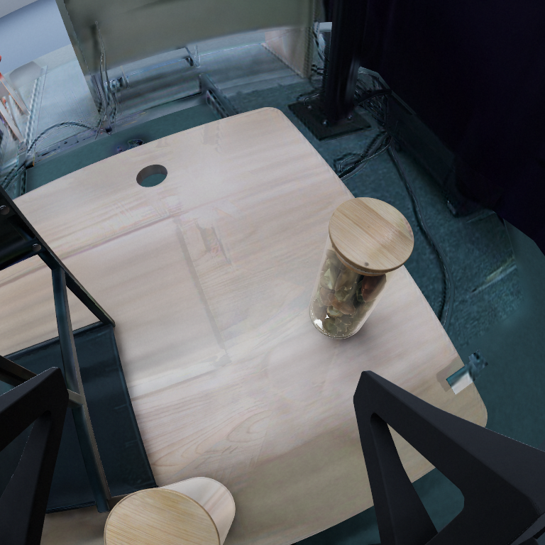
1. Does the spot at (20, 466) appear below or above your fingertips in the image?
In the image, the spot at (20, 466) is below the fingertips.
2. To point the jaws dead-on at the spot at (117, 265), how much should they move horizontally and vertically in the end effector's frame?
You'd move 12.5 centimeters left and 10.1 centimeters down.
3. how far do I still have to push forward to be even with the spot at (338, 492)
About 7.9 centimeters, forward only.
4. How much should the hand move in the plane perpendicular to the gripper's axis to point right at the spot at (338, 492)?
Correction is 11.9 centimeters right and 23.5 centimeters down.
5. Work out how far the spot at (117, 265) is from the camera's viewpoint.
Somewhere near 44.1 centimeters.
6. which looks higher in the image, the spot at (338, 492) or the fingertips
The fingertips are higher in the image.
